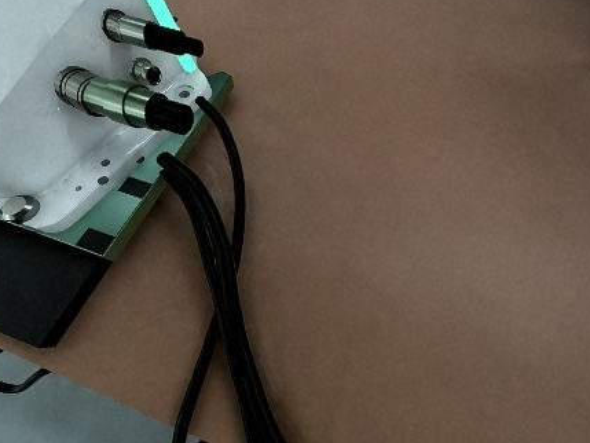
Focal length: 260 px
Operator: How far back from the lens is the point at column 112, row 24?
(A) 14.9 cm
(B) 8.6 cm
Robot: (A) 14.9 cm
Operator: Is the point at column 10, row 4 less than 5 cm away from where the picture was taken?
(A) No
(B) Yes
Robot: (A) No
Operator: Give me the range from the camera to the point at column 25, row 394.
(A) 178.1 cm
(B) 82.3 cm
Robot: (B) 82.3 cm
Operator: how far is it the point at column 542, row 227 to the point at column 10, row 4
(A) 18.3 cm
(B) 35.1 cm
Robot: (B) 35.1 cm
Operator: what depth is the point at column 542, row 227 at
(A) 31.9 cm
(B) 52.4 cm
(C) 19.4 cm
Robot: (C) 19.4 cm
Operator: Quick check: how far is the point at column 101, row 7 from the point at column 462, row 2?
(A) 78.7 cm
(B) 41.7 cm
Robot: (B) 41.7 cm
Operator: How far does the camera sit from the point at column 534, row 440?
(A) 9.3 cm
(B) 14.8 cm
Robot: (B) 14.8 cm
